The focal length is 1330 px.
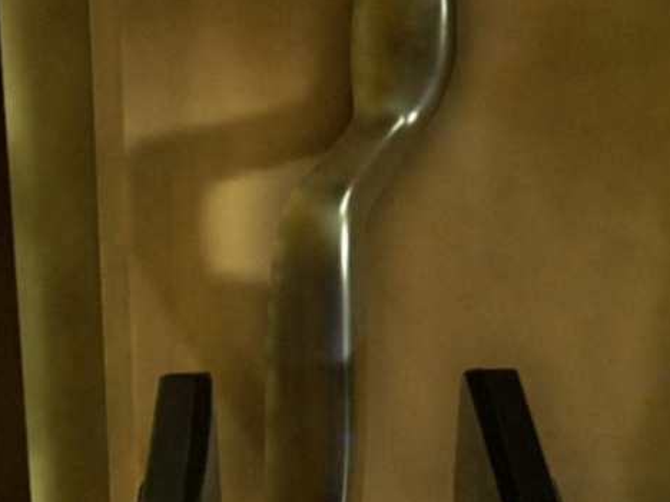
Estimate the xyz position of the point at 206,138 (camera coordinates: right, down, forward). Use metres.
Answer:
(-0.020, -0.017, 0.206)

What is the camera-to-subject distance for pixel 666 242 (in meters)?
0.169

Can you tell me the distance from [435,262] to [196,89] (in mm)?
47

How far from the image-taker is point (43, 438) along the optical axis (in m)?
0.279

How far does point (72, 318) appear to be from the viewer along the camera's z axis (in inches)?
10.38

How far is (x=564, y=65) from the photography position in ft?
0.558

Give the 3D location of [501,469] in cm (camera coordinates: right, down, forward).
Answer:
(1.7, 2.3, 14.0)

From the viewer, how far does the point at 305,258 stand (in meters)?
0.171

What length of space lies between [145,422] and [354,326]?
7.2 centimetres

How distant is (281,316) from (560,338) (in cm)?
3.8

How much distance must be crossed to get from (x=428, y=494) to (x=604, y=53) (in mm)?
72

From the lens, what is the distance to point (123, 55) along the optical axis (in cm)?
21.1

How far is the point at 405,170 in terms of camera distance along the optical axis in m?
0.187

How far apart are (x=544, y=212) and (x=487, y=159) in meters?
0.010

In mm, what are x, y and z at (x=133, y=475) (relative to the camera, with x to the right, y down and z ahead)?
(-36, 40, 237)

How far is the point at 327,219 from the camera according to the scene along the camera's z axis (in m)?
0.169

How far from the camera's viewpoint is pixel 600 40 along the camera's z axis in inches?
6.56
